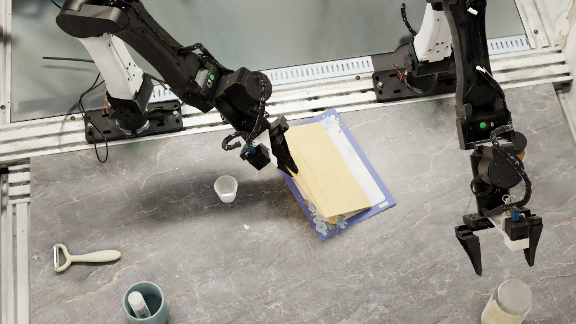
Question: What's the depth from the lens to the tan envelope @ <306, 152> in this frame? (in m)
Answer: Close to 1.73 meters.

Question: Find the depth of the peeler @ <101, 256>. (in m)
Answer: The camera is 1.65 meters from the peeler @ <101, 256>.

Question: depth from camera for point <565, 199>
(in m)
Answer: 1.70 meters.

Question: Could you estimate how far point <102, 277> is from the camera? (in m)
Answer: The camera is 1.65 meters from point <102, 277>.

